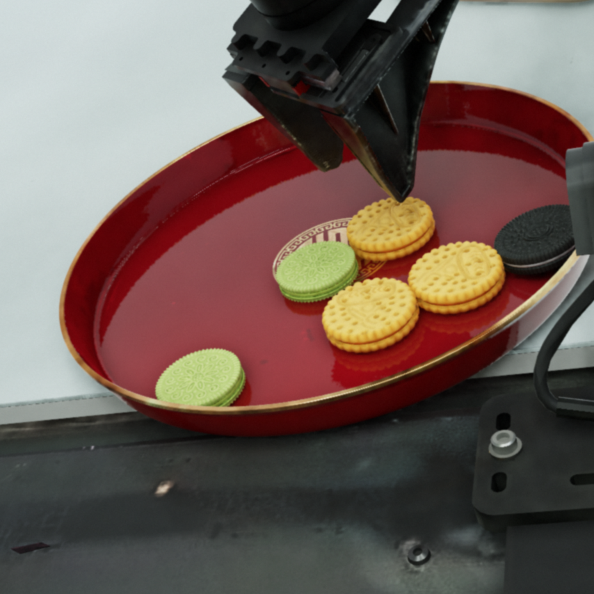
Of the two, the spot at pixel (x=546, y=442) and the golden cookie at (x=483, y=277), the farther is the golden cookie at (x=483, y=277).
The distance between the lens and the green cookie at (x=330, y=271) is twenty-five inches.
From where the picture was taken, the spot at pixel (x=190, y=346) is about twenty-five inches away.
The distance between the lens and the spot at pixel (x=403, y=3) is twenty-two inches.
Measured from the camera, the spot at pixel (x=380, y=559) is nineteen inches away.
